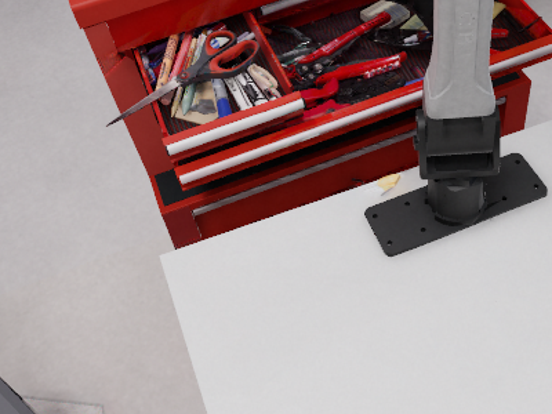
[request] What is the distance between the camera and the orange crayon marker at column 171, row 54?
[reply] 0.948 m.
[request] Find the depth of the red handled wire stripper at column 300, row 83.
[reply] 0.961 m.
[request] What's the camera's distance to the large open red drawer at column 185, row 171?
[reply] 0.871 m.
